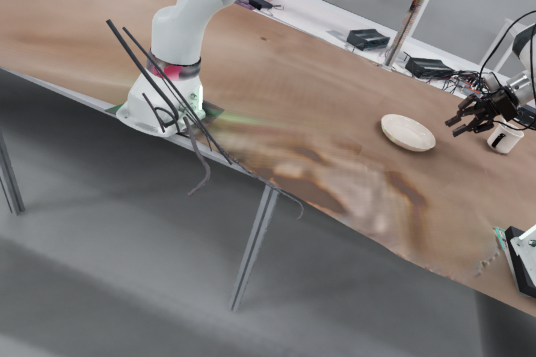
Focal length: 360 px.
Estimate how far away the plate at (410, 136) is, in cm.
119.8
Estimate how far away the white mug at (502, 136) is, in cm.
126.7
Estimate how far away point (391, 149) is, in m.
1.124
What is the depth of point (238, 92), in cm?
110.4
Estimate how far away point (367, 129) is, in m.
1.174
